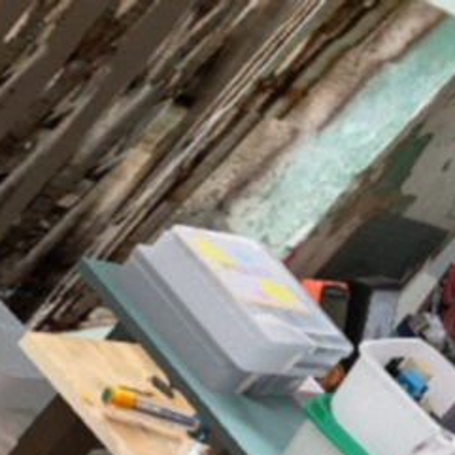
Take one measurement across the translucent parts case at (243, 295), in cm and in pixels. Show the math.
Real size ≈ 20.3 cm
Edges: (182, 224), (313, 377)
Size in pixels = sqrt((313 - 182)^2 + (377 - 224)^2) = 201 px
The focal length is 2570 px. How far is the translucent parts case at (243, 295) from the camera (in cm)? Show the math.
Distance from the camera = focal length * real size / size in pixels = 2570 * 20.3 / 201 = 259.6 cm
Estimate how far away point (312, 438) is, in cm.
234.4
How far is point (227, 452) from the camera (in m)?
2.430
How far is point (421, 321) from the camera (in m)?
3.408
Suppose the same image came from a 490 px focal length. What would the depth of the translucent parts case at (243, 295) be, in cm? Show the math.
Distance from the camera = focal length * real size / size in pixels = 490 * 20.3 / 201 = 49.5 cm
